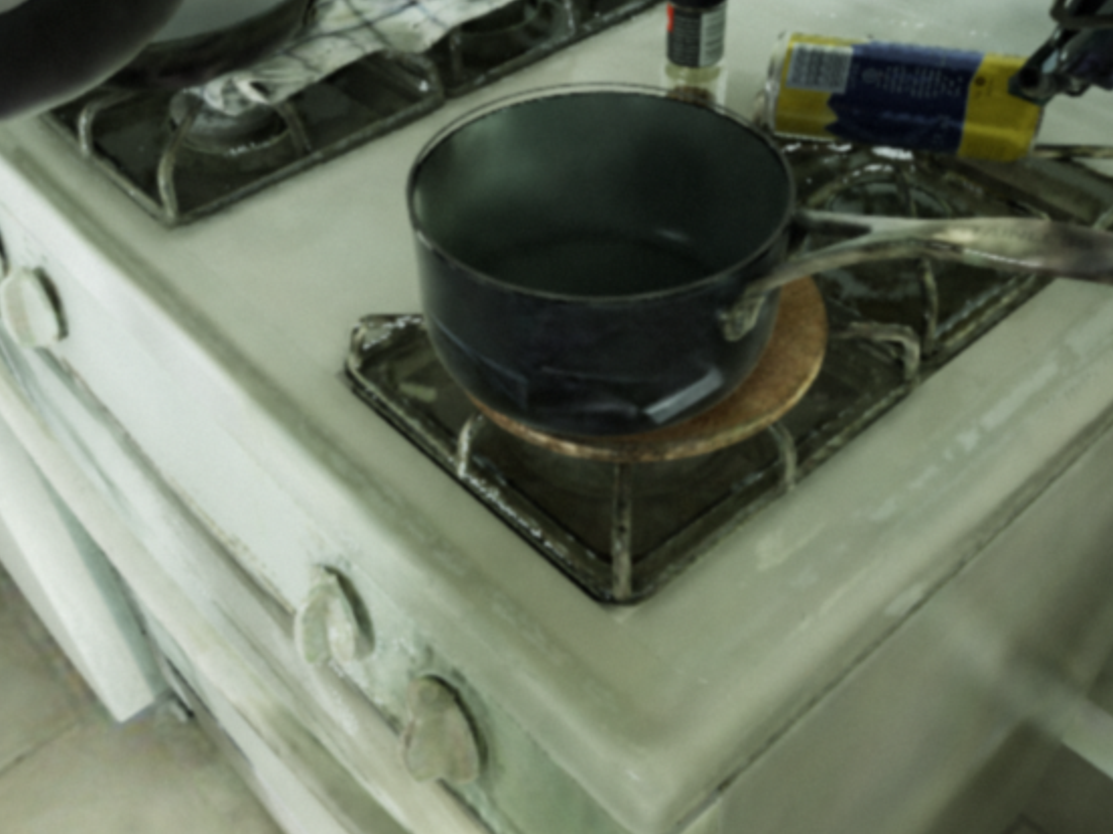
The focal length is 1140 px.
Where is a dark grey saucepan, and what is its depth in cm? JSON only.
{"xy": [529, 307], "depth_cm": 43.9}
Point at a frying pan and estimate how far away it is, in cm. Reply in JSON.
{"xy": [259, 39], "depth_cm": 71.0}
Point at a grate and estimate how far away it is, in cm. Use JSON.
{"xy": [107, 99], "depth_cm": 73.4}
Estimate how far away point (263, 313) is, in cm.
64.2
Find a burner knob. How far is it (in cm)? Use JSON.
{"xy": [321, 631], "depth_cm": 56.3}
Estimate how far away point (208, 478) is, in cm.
65.3
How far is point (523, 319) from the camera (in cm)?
44.5
